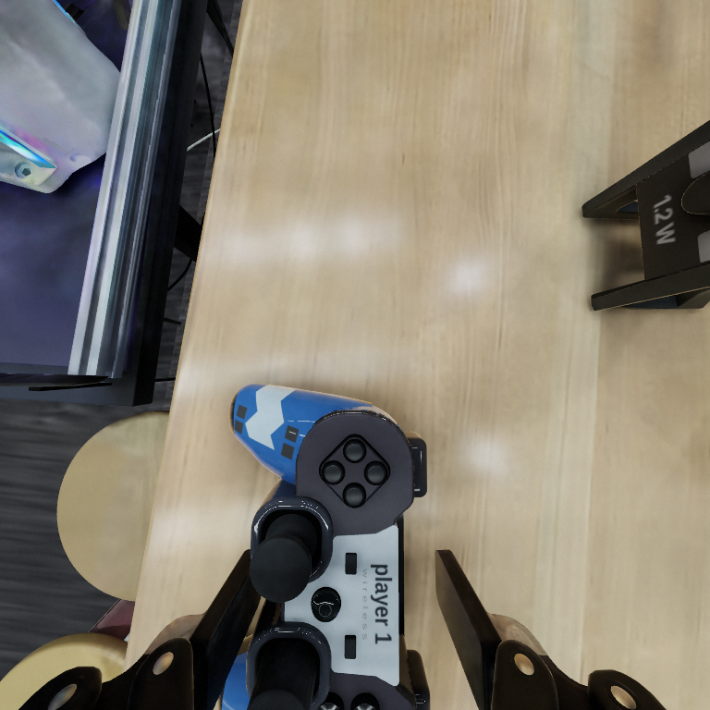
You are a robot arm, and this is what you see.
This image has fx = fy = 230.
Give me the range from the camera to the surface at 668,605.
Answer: Roughly 12.3 centimetres.
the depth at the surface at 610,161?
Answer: Roughly 14.0 centimetres.
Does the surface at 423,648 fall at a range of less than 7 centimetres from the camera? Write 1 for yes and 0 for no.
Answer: 0
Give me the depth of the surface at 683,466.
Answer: Roughly 12.8 centimetres.
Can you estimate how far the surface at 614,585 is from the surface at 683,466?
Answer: Roughly 7.5 centimetres.
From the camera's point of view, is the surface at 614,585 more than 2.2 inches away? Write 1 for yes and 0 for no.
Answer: 1
